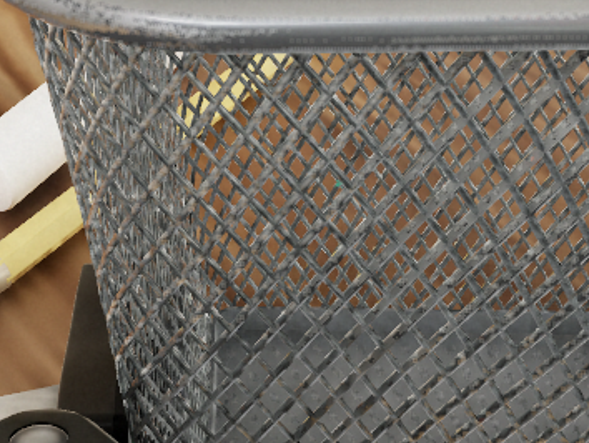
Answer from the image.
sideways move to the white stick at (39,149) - left by 62 millimeters
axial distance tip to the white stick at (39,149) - 67 millimeters
